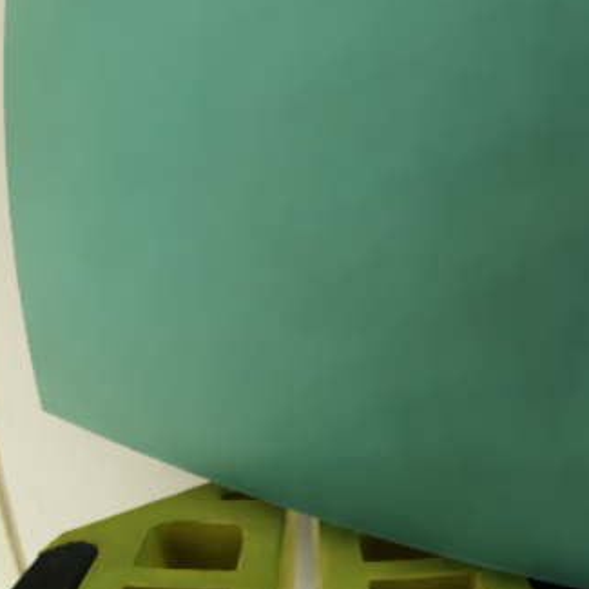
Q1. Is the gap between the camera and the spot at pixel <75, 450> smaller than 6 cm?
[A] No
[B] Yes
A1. [A] No

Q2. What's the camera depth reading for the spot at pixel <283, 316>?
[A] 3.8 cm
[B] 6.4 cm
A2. [B] 6.4 cm

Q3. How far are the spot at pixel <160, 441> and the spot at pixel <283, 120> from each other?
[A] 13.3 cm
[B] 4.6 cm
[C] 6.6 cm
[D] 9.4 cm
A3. [B] 4.6 cm

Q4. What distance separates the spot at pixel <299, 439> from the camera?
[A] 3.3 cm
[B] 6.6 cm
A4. [B] 6.6 cm

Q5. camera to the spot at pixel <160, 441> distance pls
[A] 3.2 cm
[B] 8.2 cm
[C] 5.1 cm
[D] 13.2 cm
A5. [B] 8.2 cm

